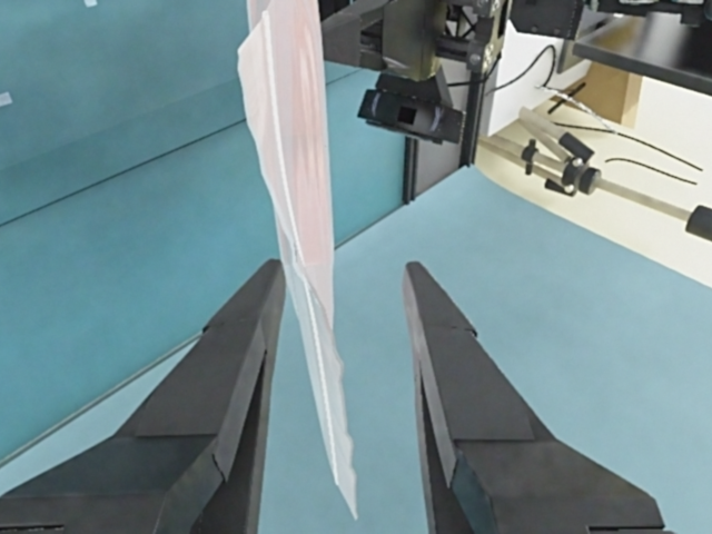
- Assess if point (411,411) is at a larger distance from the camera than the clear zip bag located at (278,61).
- Yep.
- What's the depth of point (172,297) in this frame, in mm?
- 596 mm.
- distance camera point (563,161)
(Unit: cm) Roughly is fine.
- 98 cm.
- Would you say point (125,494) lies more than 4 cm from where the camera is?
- Yep.
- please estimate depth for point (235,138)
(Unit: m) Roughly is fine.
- 0.55 m.
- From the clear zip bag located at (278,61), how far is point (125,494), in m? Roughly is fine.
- 0.07 m.
